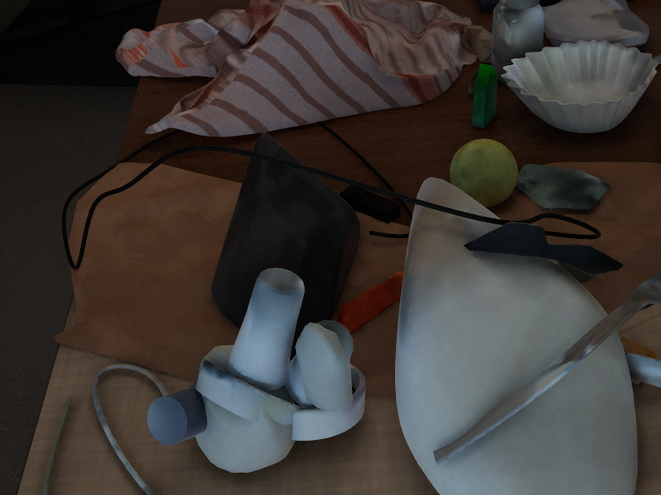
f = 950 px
Question: Is the point at (200, 381) more distant from the camera than 0.4 metres?
Answer: Yes

Question: From this vantage point, how far off is the shiny grey polygon at (583, 190)? Report lengths in metres.
Answer: 0.895

Question: What's the camera depth reading for the yellow green ball at (474, 160)? Report lengths in metres.
Answer: 0.873

Question: How much farther into the scene does the point at (159, 99) lie than the point at (546, 409)? Report lengths in metres.
Answer: 0.482

Question: How far from the camera would you say the striped cloth at (351, 64) is? Report lengths in metres.
Answer: 1.052

Question: The white gadget at (342, 391) is how far from the camera? Report lengths in metres.
Answer: 0.640

